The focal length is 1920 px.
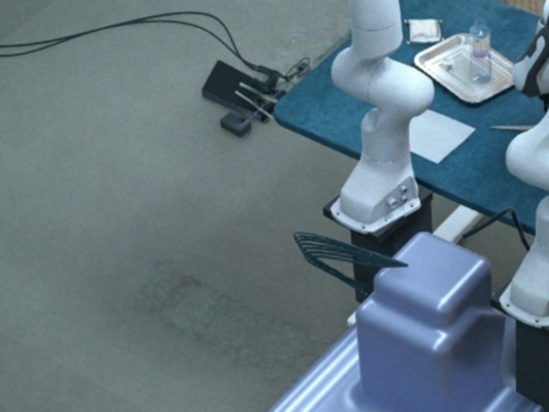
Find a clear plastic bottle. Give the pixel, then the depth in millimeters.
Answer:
(480, 37), 4793 millimeters

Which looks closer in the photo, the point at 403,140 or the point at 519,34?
the point at 403,140

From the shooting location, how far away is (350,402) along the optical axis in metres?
4.591

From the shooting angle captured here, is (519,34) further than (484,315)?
Yes

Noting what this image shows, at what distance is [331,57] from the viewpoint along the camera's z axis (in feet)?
16.512

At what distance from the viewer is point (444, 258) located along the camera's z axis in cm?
438.2

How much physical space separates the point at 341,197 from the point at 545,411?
2.272 ft

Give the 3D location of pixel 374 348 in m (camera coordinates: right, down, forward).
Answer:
(0.230, 0.328, 4.423)

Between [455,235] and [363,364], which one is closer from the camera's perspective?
[363,364]

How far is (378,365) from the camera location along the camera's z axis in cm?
445.2

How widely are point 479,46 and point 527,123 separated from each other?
0.229m

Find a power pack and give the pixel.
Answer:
(238, 124)

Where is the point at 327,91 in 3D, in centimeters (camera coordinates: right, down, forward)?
(13.5, -29.4, 492.7)

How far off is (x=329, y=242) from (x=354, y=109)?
559 mm

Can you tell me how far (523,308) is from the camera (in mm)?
4232

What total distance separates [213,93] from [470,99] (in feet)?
4.763

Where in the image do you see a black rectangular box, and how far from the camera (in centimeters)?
(224, 76), 615.7 centimeters

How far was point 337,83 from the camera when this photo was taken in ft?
14.418

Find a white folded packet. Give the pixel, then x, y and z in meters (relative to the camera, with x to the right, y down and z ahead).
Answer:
(430, 33), at (0.408, -0.452, 5.040)

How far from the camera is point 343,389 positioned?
4.628 m

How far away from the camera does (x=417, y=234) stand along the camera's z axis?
4456mm
